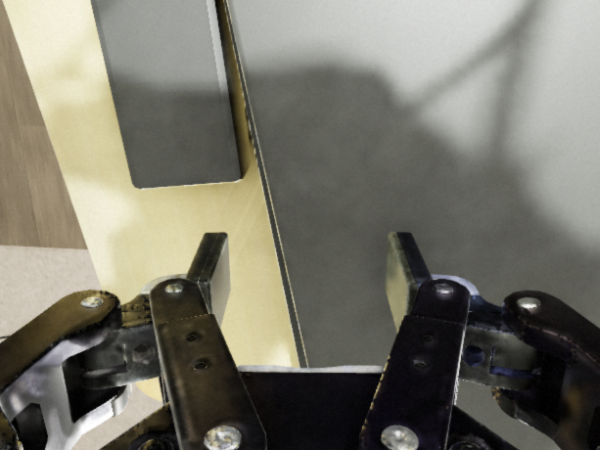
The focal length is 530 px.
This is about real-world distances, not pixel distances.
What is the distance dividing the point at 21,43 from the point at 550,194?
0.955 feet

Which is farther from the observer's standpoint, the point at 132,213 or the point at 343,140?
the point at 132,213

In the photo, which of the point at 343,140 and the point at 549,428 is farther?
the point at 343,140

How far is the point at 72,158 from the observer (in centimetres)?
32.8

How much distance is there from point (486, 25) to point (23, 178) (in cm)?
158.5

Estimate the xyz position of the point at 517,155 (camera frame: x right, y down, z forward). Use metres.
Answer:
(0.080, -0.026, 0.194)

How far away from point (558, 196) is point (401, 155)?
2.40 inches

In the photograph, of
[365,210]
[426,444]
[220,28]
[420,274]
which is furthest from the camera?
[220,28]

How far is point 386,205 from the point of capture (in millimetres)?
205

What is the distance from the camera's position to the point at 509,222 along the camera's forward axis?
0.203m

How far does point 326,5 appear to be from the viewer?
18.1 cm

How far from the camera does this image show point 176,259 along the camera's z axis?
347 millimetres

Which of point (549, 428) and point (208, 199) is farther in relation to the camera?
point (208, 199)

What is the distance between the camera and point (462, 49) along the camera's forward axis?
7.17 inches

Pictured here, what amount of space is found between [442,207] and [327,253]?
0.049 metres

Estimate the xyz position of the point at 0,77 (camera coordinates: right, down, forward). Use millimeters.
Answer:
(-797, -392, 1409)

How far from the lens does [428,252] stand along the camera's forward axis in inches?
8.30

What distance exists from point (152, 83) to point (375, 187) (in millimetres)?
139

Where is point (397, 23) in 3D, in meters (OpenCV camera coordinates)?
(0.034, -0.069, 0.181)

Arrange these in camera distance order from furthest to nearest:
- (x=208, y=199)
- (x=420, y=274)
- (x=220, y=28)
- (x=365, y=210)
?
(x=208, y=199)
(x=220, y=28)
(x=365, y=210)
(x=420, y=274)

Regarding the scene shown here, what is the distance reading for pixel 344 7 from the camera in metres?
0.180

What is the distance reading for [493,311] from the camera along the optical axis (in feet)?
0.418

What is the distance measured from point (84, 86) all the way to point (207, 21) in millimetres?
98
